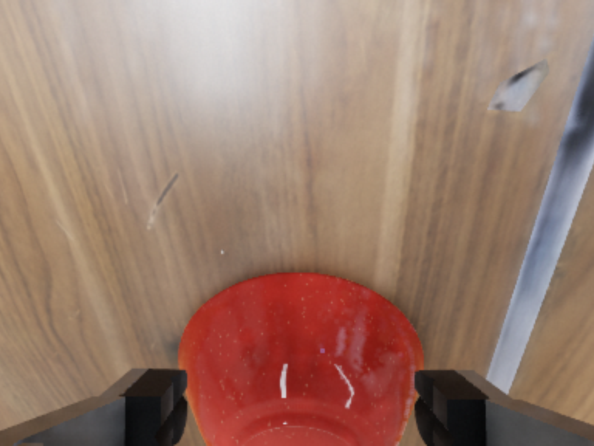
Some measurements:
Question: Give the depth of the surface at 517,59 relative to the camera. Measure in cm.
Answer: 12.7 cm.

Question: Camera-wise, the surface at 0,62 or the surface at 588,192, which is closer?
Answer: The surface at 0,62.

Question: Looking at this photo, what's the depth of the surface at 429,132 (cm)?
Answer: 13.9 cm.

Question: Checking: how far is the surface at 17,143 from my camera right now (cm)?
Answer: 14.0 cm.

Question: Tell me the distance between the surface at 518,147 and the surface at 17,143. Measure in cm.
Answer: 24.0 cm.

Question: Find out if the surface at 523,168 is farther than 8 cm from the camera
Reply YES or NO.
Answer: YES.

Question: Using depth, how far is the surface at 588,192 from the surface at 429,132 (cm)?
Answer: 8.5 cm.

Question: distance camera the surface at 518,147
Measure in cm.
Answer: 14.2 cm.

